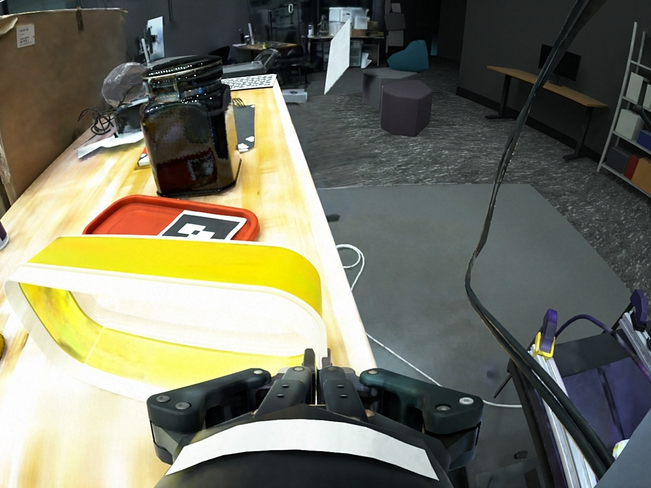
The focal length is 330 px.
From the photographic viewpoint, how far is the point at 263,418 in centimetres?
6.0

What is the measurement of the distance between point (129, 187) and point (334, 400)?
1.630 ft

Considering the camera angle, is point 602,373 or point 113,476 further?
point 602,373

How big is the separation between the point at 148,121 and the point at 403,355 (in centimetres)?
127.5

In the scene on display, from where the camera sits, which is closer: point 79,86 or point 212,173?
point 212,173

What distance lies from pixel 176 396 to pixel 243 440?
77 mm

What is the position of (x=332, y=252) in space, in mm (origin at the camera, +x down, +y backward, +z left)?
(9, -339, -7)

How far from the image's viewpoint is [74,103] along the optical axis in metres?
0.668

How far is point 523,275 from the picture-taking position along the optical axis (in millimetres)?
1677

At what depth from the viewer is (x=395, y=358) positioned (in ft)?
4.313

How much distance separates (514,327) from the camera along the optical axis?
140.1 cm

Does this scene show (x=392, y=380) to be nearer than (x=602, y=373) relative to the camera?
Yes

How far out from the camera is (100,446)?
0.173m

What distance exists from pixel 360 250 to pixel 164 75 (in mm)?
1605

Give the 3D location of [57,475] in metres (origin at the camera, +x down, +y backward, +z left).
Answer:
(0.170, -0.146, 0.197)

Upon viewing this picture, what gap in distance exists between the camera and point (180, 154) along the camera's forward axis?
15.28 inches

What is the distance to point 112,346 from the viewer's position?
239mm
